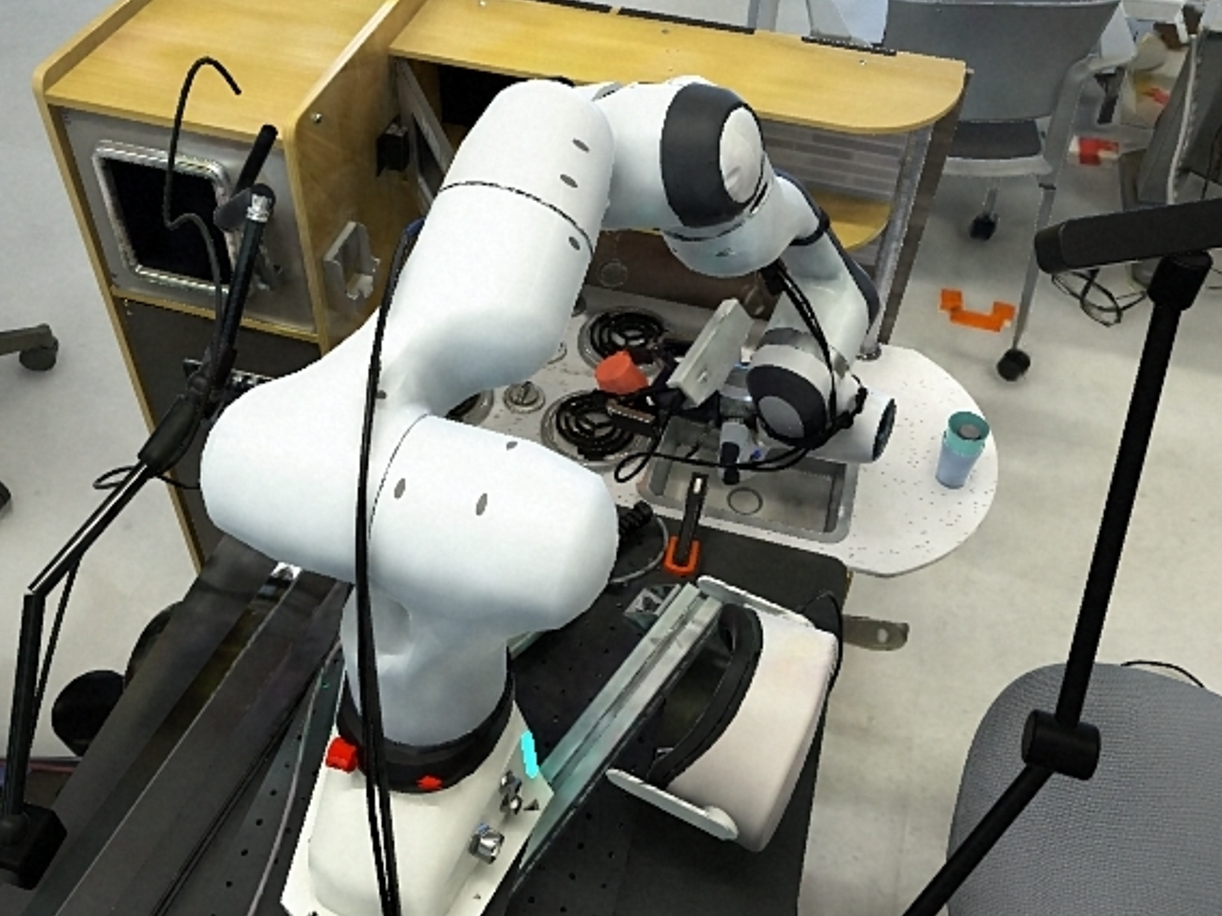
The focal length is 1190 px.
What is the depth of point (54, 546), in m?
2.004
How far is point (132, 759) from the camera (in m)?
0.994
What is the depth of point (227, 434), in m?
0.688
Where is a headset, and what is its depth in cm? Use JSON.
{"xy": [736, 753], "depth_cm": 85.7}
